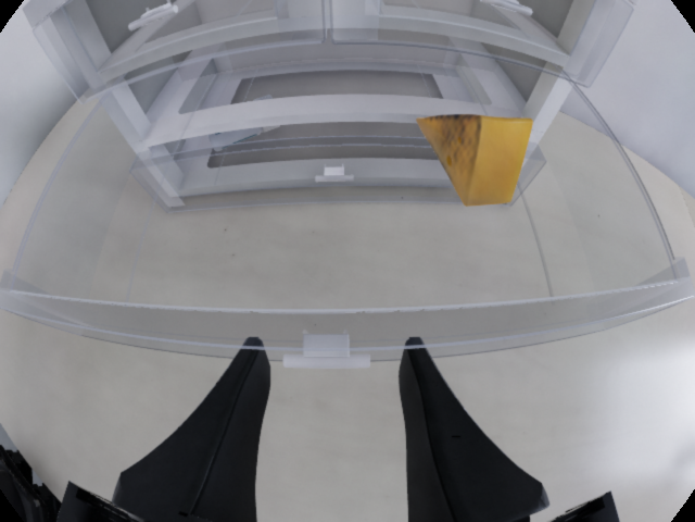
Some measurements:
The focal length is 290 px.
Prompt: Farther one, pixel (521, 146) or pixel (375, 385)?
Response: pixel (375, 385)

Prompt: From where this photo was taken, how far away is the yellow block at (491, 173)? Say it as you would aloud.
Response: thirteen centimetres

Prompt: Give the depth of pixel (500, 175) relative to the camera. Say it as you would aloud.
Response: thirteen centimetres

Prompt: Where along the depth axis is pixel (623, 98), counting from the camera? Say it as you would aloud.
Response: twenty-four centimetres

